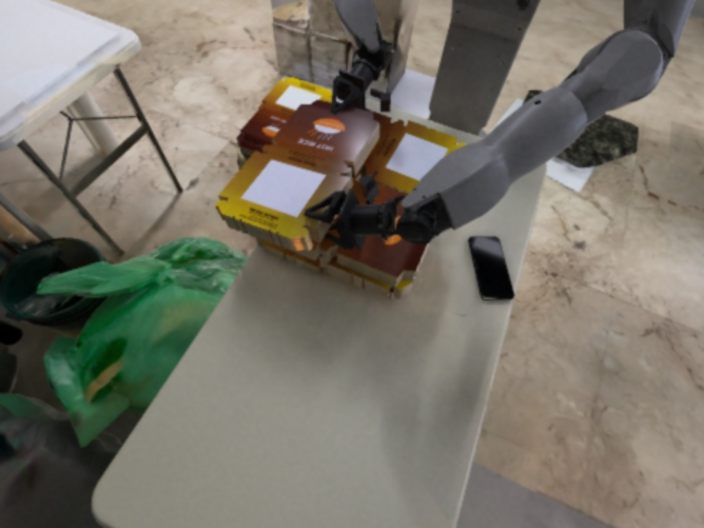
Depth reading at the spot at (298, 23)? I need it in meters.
2.14 m
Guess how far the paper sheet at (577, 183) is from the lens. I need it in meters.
2.11 m
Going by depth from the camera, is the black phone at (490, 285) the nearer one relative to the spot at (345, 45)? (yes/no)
yes
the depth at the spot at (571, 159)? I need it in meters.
2.16 m
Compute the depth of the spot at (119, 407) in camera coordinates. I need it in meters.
1.09 m
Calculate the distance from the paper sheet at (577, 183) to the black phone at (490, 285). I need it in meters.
1.55 m
